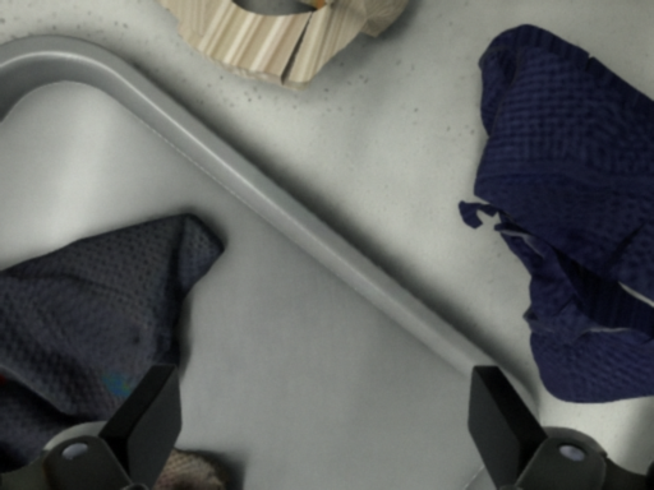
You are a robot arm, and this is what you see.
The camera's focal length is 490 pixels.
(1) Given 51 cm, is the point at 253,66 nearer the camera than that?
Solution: yep
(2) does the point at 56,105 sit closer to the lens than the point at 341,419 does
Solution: yep
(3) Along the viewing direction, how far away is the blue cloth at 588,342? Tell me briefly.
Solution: It's about 27.4 cm away.
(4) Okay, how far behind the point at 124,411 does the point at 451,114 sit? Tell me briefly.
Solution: 18.6 cm farther.
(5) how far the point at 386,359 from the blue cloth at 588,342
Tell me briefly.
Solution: I get 11.9 cm.
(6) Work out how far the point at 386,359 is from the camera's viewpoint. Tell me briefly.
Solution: That's 32.0 cm.
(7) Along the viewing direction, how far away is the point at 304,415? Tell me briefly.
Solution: About 31.8 cm from the camera.
